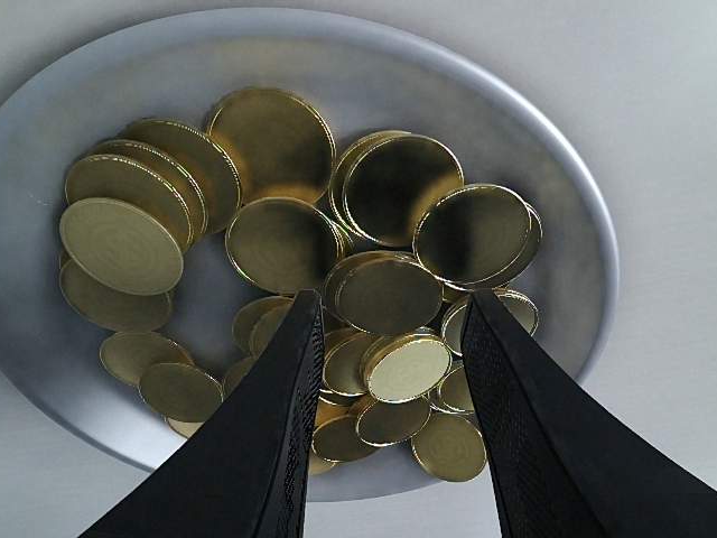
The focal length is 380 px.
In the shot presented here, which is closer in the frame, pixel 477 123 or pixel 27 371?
pixel 477 123

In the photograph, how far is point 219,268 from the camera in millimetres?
125

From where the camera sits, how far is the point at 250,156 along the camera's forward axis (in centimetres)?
10.1

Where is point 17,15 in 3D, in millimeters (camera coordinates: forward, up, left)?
(87, 57, 76)

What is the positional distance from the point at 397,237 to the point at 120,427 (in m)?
0.141

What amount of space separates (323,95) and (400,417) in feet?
0.421

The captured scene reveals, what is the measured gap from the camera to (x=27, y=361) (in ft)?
0.430

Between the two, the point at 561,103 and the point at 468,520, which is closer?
the point at 561,103

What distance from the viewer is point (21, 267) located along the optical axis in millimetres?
116

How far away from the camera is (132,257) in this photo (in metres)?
0.113

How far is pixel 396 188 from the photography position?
0.104m

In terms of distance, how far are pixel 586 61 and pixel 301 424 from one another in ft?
0.358

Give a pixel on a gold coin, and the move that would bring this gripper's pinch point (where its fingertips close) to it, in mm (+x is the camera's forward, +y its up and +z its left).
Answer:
[397,283], offset (5, 8, -1)

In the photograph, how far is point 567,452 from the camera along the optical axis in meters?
0.059

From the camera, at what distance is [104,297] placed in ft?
0.413

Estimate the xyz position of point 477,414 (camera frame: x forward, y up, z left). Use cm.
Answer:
(9.9, -3.8, -3.1)

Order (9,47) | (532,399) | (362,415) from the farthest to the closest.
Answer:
(362,415) → (9,47) → (532,399)

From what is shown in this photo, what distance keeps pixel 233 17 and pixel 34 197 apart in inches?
2.97
